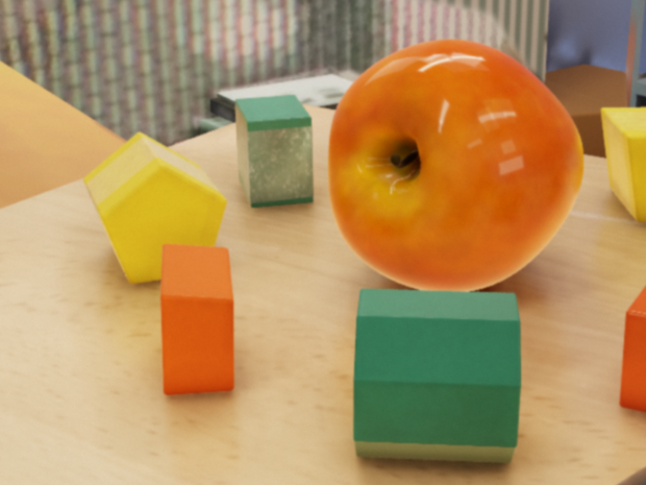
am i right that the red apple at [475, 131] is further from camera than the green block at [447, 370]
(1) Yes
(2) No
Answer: (1)
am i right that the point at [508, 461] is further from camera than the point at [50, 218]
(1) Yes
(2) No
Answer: (2)
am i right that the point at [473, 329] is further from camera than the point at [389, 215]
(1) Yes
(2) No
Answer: (2)
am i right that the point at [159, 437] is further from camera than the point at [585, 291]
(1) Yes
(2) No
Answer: (2)
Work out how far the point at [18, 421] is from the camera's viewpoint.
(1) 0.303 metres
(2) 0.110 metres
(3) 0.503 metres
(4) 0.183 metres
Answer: (1)
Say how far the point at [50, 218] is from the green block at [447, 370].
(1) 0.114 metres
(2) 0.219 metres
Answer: (2)
